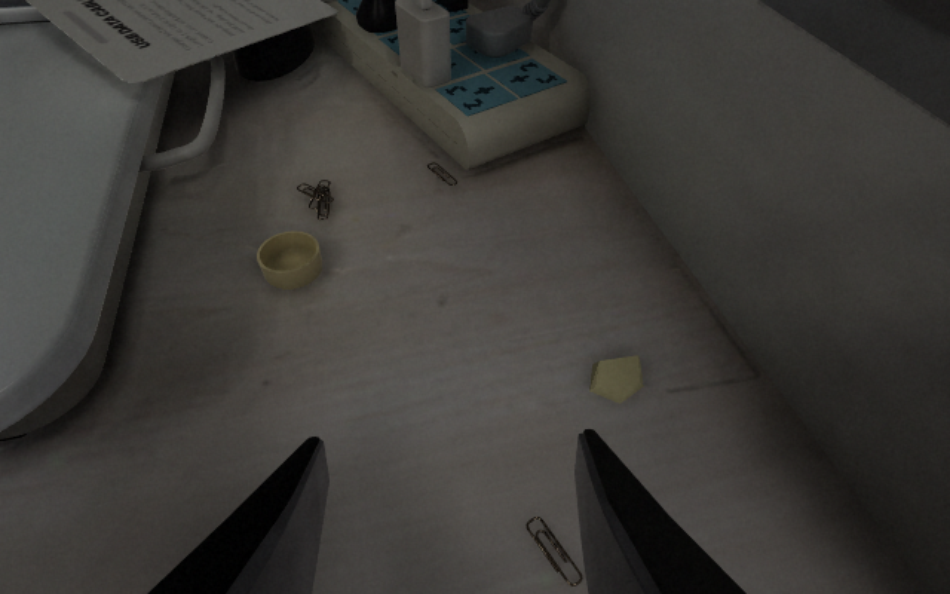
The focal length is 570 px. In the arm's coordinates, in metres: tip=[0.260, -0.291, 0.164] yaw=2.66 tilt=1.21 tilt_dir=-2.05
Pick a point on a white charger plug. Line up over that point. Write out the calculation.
White charger plug: pixel (428, 70)
Spot straight below the gripper: below the picture
Offset right in the picture: about -0.024 m
Offset up in the picture: about 0.293 m
Picture right, in the arm's axes = (cos(yaw), sin(yaw)) = (cos(2.66), sin(2.66)) = (-0.886, 0.463)
Picture up, in the arm's axes = (-sin(yaw), cos(yaw)) = (-0.463, -0.886)
Move = offset right * picture right + offset up * picture up = -0.024 * (-0.886, 0.463) + 0.293 * (-0.463, -0.886) = (-0.114, -0.271) m
Goal = tip + move = (0.260, -0.291) + (-0.114, -0.271) = (0.146, -0.562) m
Length of the move = sqrt((-0.114)^2 + (-0.271)^2) = 0.294 m
Lined up before the move (within 0.02 m)? 0.294 >= 0.02, so no
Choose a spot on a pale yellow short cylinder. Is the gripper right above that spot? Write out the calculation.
Pale yellow short cylinder: pixel (284, 250)
Spot straight below the gripper: below the picture
Offset right in the picture: about -0.097 m
Offset up in the picture: about 0.176 m
Picture right, in the arm's axes = (cos(yaw), sin(yaw)) = (cos(2.66), sin(2.66)) = (-0.886, 0.463)
Picture up, in the arm's axes = (-sin(yaw), cos(yaw)) = (-0.463, -0.886)
Move = offset right * picture right + offset up * picture up = -0.097 * (-0.886, 0.463) + 0.176 * (-0.463, -0.886) = (0.004, -0.201) m
Goal = tip + move = (0.260, -0.291) + (0.004, -0.201) = (0.264, -0.492) m
Length of the move = sqrt(0.004^2 + (-0.201)^2) = 0.201 m
Lined up (within 0.02 m)? 0.201 >= 0.02, so no
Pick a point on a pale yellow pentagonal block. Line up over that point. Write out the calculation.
Pale yellow pentagonal block: pixel (619, 382)
Spot straight below the gripper: below the picture
Offset right in the picture: about 0.066 m
Offset up in the picture: about 0.094 m
Picture right, in the arm's axes = (cos(yaw), sin(yaw)) = (cos(2.66), sin(2.66)) = (-0.886, 0.463)
Picture up, in the arm's axes = (-sin(yaw), cos(yaw)) = (-0.463, -0.886)
Move = offset right * picture right + offset up * picture up = 0.066 * (-0.886, 0.463) + 0.094 * (-0.463, -0.886) = (-0.102, -0.053) m
Goal = tip + move = (0.260, -0.291) + (-0.102, -0.053) = (0.158, -0.344) m
Length of the move = sqrt((-0.102)^2 + (-0.053)^2) = 0.115 m
Lined up before the move (within 0.02 m)? 0.115 >= 0.02, so no
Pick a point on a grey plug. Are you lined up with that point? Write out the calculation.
Grey plug: pixel (487, 27)
Spot straight below the gripper: below the picture
Offset right in the picture: about 0.012 m
Offset up in the picture: about 0.340 m
Picture right, in the arm's axes = (cos(yaw), sin(yaw)) = (cos(2.66), sin(2.66)) = (-0.886, 0.463)
Picture up, in the arm's axes = (-sin(yaw), cos(yaw)) = (-0.463, -0.886)
Move = offset right * picture right + offset up * picture up = 0.012 * (-0.886, 0.463) + 0.340 * (-0.463, -0.886) = (-0.168, -0.296) m
Goal = tip + move = (0.260, -0.291) + (-0.168, -0.296) = (0.092, -0.587) m
Length of the move = sqrt((-0.168)^2 + (-0.296)^2) = 0.340 m
Lined up (within 0.02 m)? 0.340 >= 0.02, so no
